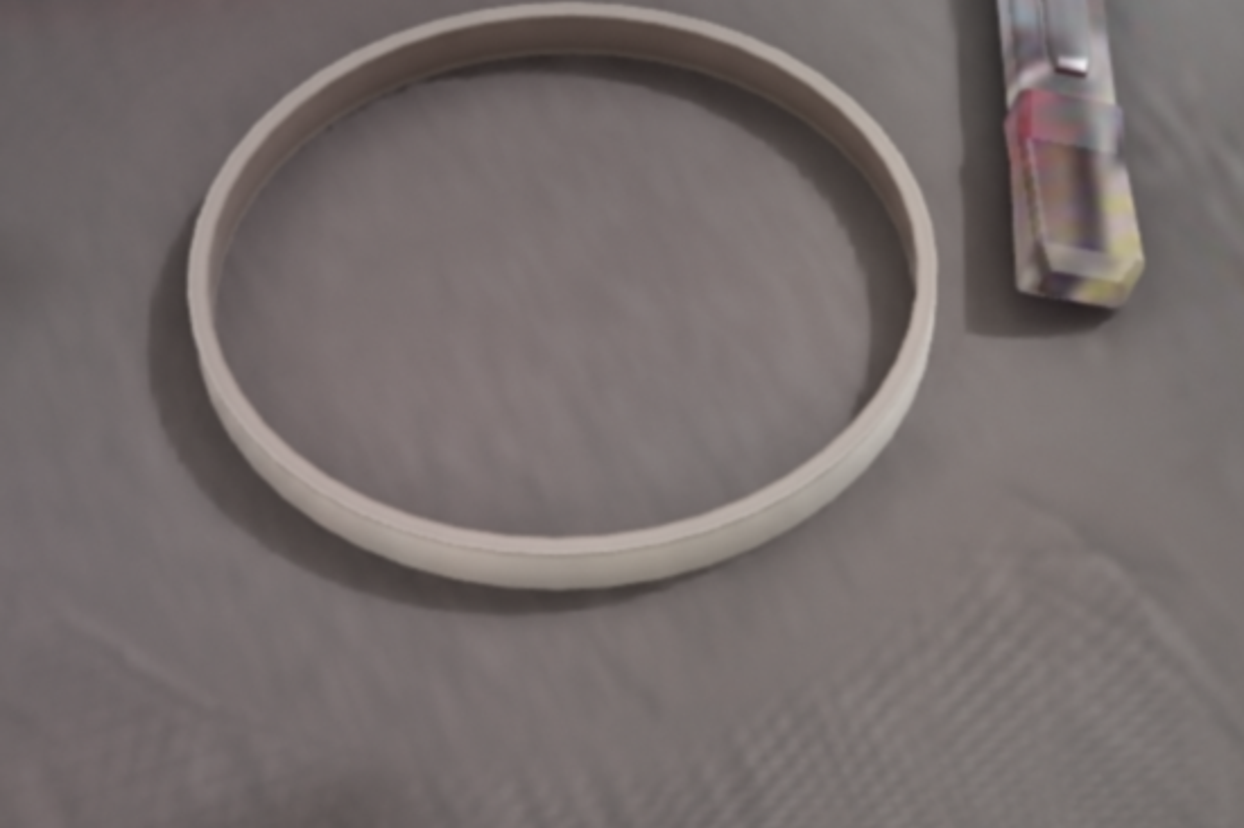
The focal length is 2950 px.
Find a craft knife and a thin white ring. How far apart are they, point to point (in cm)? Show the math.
Craft knife: pixel (1048, 84), depth ≈ 34.3 cm
Thin white ring: pixel (752, 73), depth ≈ 35.0 cm
Offset in the image plane ≈ 3.4 cm
Depth offset = 35.0 - 34.3 = 0.7 cm
Straight-line distance = sqrt(offset in the image plane^2 + depth offset^2) = sqrt(3.4^2 + 0.7^2) = 3.5 cm
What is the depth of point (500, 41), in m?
0.353
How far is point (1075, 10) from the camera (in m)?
0.349
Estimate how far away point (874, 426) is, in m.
0.314
